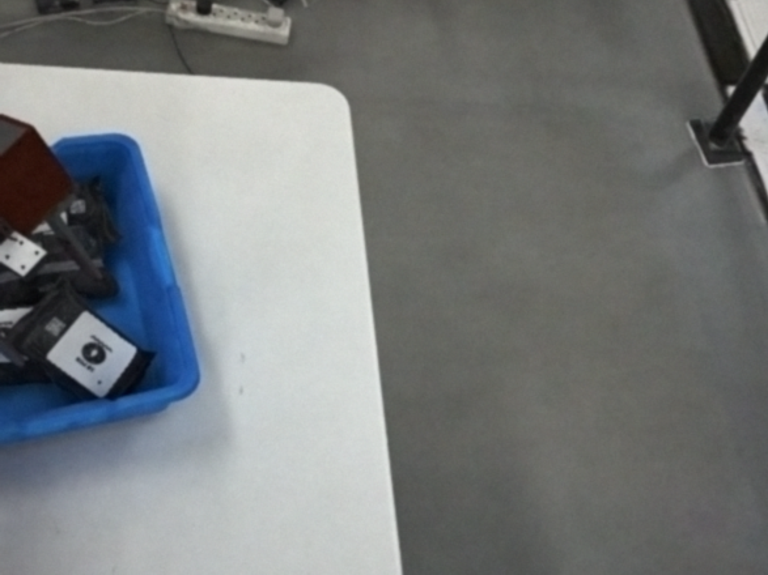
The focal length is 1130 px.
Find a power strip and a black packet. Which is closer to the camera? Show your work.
Power strip: at (278, 24), depth ≈ 246.3 cm
Black packet: at (56, 345), depth ≈ 105.5 cm
Comparison: 105.5 < 246.3
Closer: black packet
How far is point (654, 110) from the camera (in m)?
2.690
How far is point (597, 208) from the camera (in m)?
2.452
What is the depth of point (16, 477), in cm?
102.7
